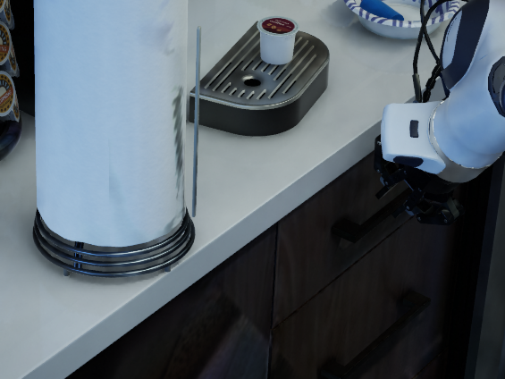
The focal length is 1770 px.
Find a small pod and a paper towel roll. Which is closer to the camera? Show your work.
Small pod: at (271, 48), depth: about 209.0 cm
Paper towel roll: at (114, 57), depth: about 166.3 cm
Depths: 166.3 < 209.0
Answer: paper towel roll
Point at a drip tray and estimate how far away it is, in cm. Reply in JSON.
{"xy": [231, 122], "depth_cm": 203.5}
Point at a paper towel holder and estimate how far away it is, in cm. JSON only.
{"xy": [188, 223], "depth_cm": 184.6}
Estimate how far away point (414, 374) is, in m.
2.48
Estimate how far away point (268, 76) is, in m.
2.08
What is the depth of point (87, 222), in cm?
175.4
